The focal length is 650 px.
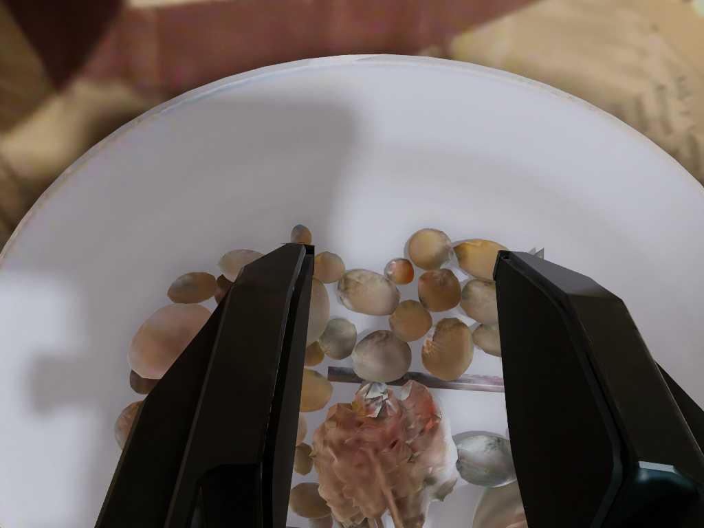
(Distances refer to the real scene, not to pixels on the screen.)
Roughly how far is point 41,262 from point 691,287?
5.07 inches

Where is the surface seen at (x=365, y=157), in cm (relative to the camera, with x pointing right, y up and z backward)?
(0.3, 2.0, -12.4)

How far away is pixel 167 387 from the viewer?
0.073 metres

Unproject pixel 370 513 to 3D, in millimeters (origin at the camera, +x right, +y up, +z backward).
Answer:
(4, -57, -149)

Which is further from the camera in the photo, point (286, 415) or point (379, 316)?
point (379, 316)

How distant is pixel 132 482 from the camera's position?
6.3cm

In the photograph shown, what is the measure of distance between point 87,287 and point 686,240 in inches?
4.69

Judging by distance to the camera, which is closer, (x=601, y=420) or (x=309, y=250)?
(x=601, y=420)

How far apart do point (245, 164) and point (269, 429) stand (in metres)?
0.070

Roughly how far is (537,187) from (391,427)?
0.198ft

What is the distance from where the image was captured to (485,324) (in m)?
0.139

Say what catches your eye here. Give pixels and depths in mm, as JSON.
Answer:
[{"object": "brown stone", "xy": [436, 247], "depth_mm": 132}, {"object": "pebble", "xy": [445, 283], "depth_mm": 135}]

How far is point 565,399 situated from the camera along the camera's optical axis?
7.4 centimetres

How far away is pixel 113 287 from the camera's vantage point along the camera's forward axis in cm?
13.7

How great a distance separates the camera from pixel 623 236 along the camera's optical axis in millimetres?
126

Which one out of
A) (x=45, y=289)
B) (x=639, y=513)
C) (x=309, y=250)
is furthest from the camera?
(x=45, y=289)

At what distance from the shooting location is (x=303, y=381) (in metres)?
0.146

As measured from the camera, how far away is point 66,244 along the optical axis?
0.127 metres
